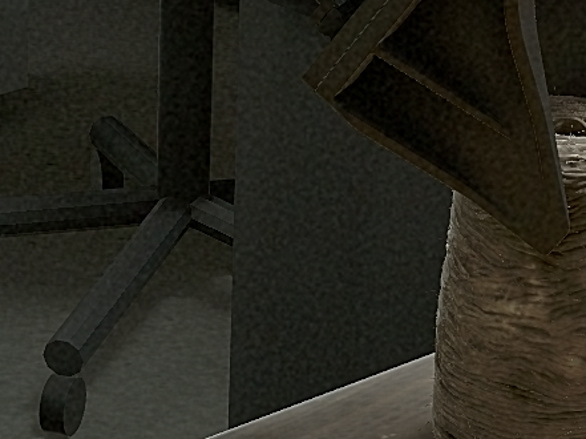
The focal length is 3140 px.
Which is closer: pixel (461, 109), pixel (299, 349)?
Answer: Pixel (461, 109)
Tell me: pixel (265, 329) or pixel (411, 84), which is nearer the camera?
Answer: Pixel (411, 84)
Could you tell me how far apart pixel (265, 329) and pixel (481, 128) really are?
Answer: Around 0.61 metres
What's the camera depth reading for pixel (481, 128)?
Answer: Around 0.89 metres
Pixel (343, 145): more than 0.8 metres from the lens or not? Return a boolean.
Answer: True
Tell me the distance between the camera and pixel (55, 401).
Answer: Around 2.89 metres
